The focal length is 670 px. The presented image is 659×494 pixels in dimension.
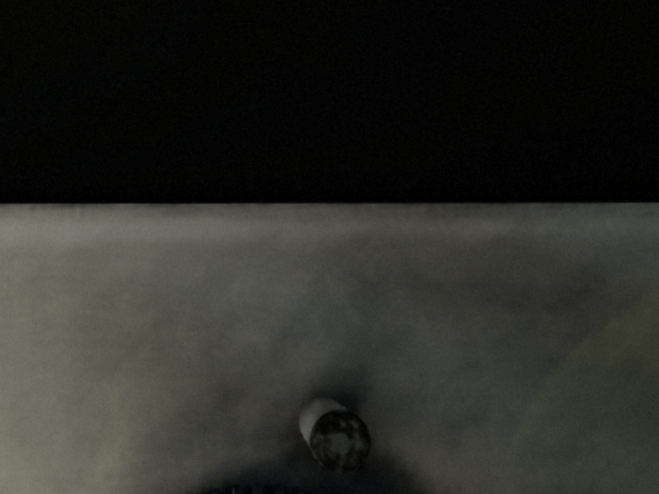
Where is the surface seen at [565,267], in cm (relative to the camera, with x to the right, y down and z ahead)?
(3.9, 0.3, 11.5)

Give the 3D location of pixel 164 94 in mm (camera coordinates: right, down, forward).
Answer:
(-30, -28, 119)

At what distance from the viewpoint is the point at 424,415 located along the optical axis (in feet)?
0.358

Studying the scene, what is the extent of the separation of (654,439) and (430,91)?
6.9 cm

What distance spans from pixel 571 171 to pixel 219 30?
6.9 centimetres

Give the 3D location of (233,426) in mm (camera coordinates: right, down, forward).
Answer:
(-15, 28, 105)

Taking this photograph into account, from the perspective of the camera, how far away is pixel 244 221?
0.110m

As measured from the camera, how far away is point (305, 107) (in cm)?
12.1

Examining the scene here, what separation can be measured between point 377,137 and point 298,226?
2.4 centimetres

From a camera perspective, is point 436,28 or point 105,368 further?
point 436,28

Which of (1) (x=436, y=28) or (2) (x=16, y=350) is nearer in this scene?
(2) (x=16, y=350)

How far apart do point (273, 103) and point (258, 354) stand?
4.6 cm

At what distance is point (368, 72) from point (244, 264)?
0.143 ft

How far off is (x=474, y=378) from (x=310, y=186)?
4.3 centimetres

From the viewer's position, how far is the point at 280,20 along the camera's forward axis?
0.123m

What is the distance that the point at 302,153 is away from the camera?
0.120 meters

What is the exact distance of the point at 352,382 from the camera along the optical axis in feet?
0.356

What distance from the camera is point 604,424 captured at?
112mm

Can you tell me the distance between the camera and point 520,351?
112mm

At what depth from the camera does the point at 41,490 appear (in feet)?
0.330
